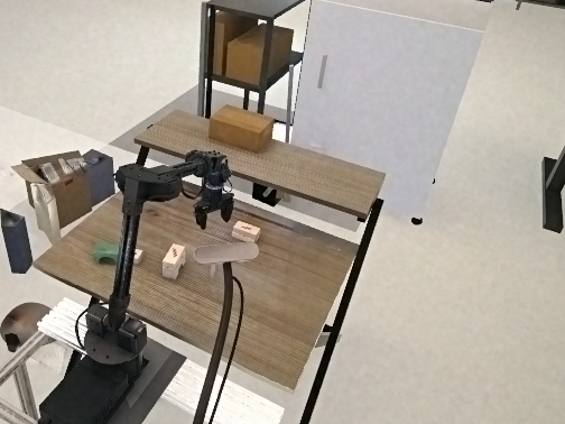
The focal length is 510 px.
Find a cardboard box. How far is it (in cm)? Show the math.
Location: (222, 129)
Opposite edges: (209, 119), (272, 137)
Size in the image = √((272 − 209)² + (137 − 119)²) = 66 px
Real size ≈ 17.7 cm
Distance = focal length × real size ÷ size in the image = 510 × 17.7 ÷ 66 = 136.8 cm
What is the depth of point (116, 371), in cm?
87.6
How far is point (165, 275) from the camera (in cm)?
112.1
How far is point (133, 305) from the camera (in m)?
1.05
